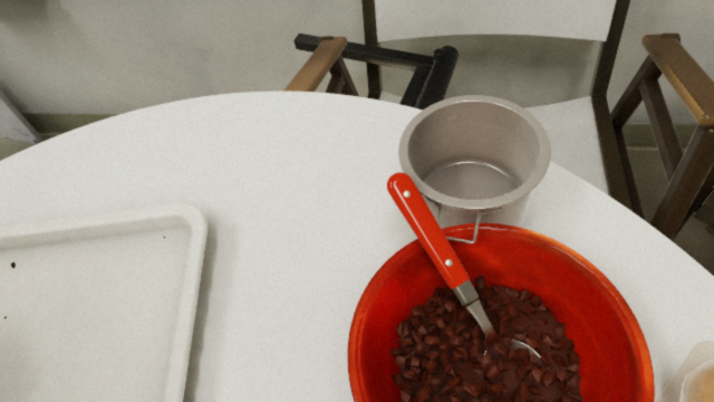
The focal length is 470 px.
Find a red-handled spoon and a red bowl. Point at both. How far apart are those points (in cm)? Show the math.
Red-handled spoon: at (441, 258), depth: about 29.9 cm
Red bowl: at (528, 267), depth: about 31.1 cm
Difference in the image plane: about 6.0 cm
Depth difference = 31.1 - 29.9 = 1.2 cm
Distance = sqrt(difference in the image plane^2 + depth difference^2) = sqrt(6.0^2 + 1.2^2) = 6.1 cm
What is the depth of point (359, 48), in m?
0.869
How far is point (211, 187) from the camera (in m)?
0.436
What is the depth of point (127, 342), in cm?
35.8
